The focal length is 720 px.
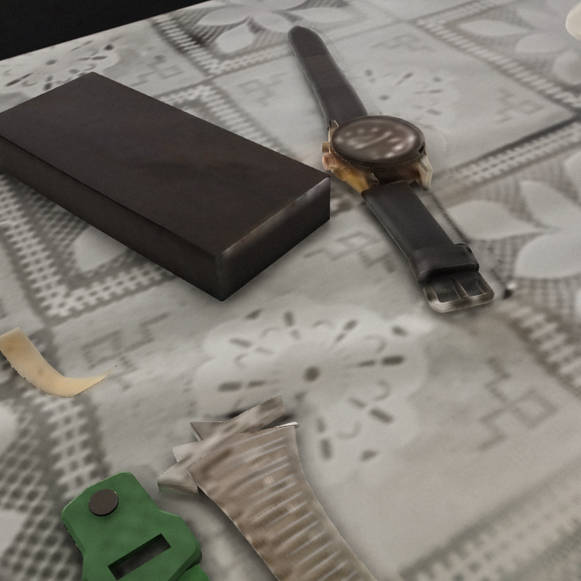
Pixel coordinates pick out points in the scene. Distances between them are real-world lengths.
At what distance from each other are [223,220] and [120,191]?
4.7 cm

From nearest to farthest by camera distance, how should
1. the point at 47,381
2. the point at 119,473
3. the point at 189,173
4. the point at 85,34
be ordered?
the point at 119,473, the point at 47,381, the point at 189,173, the point at 85,34

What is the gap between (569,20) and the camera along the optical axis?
374 mm

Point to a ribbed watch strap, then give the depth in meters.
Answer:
[255,501], 0.204 meters

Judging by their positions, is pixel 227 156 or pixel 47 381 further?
pixel 227 156

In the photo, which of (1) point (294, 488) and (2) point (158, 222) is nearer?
(1) point (294, 488)

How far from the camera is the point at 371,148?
0.319 m

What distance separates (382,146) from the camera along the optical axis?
320mm

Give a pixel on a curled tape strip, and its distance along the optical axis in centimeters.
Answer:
(41, 377), 24.2 centimeters

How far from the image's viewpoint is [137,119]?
1.070ft

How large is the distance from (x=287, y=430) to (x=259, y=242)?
79 mm

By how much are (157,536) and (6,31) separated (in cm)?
51.8

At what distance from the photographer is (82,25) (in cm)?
62.3

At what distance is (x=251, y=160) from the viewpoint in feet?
0.982

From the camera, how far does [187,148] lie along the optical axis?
0.307 meters

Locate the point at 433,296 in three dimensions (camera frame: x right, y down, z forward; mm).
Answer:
(52, 2, 263)

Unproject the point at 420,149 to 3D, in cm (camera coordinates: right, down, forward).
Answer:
(5.7, -6.2, 31.8)

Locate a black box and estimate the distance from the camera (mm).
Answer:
[203, 178], 290 mm

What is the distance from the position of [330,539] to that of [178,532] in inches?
1.62

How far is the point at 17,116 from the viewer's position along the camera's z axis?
1.083ft
